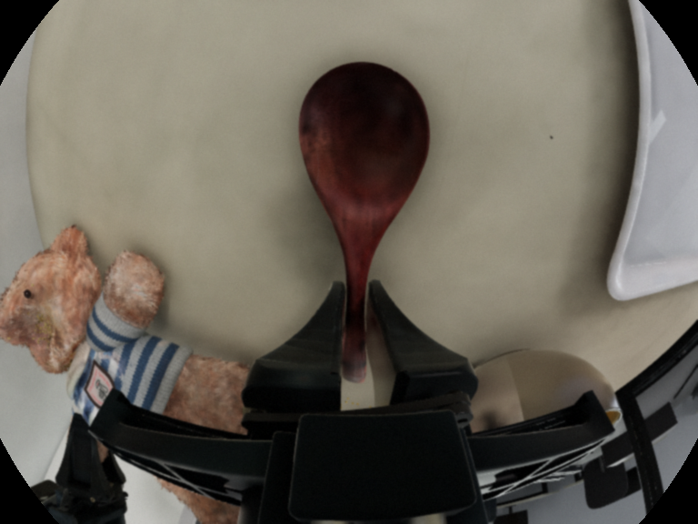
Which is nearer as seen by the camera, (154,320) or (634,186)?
(634,186)

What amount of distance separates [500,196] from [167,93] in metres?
0.159

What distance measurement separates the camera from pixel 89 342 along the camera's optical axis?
12.3 cm

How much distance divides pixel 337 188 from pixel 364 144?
0.74 inches

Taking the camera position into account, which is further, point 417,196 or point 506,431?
point 417,196

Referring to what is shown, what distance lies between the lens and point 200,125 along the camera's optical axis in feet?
0.322

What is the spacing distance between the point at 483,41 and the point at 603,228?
11.0 cm

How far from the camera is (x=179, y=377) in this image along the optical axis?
0.155 metres

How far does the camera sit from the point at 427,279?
0.130 metres

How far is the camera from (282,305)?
0.507 feet

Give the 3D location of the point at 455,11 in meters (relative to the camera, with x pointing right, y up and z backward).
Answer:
(0.038, 0.090, -0.061)

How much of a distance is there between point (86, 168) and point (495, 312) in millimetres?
282

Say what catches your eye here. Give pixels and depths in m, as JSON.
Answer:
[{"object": "dark red spoon", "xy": [368, 108], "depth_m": 0.074}]

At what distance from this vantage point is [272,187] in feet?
0.371

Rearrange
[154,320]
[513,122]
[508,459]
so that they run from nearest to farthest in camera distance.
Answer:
[508,459] → [513,122] → [154,320]

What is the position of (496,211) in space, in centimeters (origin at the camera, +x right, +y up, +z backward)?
(6.5, 2.2, -10.5)

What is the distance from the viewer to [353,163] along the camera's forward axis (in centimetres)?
9.0

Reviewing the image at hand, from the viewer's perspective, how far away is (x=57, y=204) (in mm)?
137
